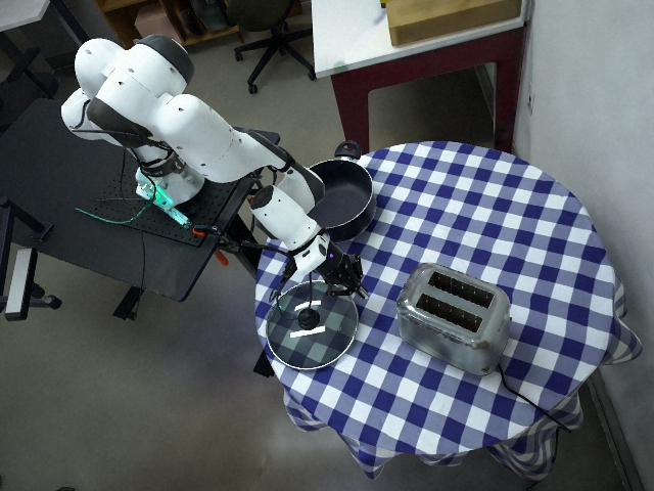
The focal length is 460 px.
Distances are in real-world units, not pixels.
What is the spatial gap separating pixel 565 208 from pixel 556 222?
5.2cm

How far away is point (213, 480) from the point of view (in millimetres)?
1790

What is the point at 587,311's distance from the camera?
106.1 cm

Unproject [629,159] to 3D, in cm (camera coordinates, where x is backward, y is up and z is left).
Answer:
(-112.2, 20.8, -73.1)

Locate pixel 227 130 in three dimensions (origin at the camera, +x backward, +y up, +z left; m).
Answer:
(-0.859, 0.212, 0.184)

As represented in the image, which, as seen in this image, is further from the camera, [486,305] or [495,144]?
[495,144]

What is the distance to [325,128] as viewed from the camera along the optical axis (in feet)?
8.818

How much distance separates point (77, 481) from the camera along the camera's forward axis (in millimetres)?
1919

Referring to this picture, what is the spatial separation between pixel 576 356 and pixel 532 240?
0.307 metres

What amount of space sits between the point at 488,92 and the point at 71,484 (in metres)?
2.679

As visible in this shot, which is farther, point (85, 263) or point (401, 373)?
point (85, 263)

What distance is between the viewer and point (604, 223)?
1.330 metres

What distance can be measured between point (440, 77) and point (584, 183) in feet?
4.870

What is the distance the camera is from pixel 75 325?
235.7cm

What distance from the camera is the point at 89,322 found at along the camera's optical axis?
234.5cm

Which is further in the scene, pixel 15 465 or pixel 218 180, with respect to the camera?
pixel 15 465

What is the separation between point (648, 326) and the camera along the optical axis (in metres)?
1.175

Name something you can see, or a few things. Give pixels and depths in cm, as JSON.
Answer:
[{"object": "silver toaster", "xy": [436, 308], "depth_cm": 101.2}]
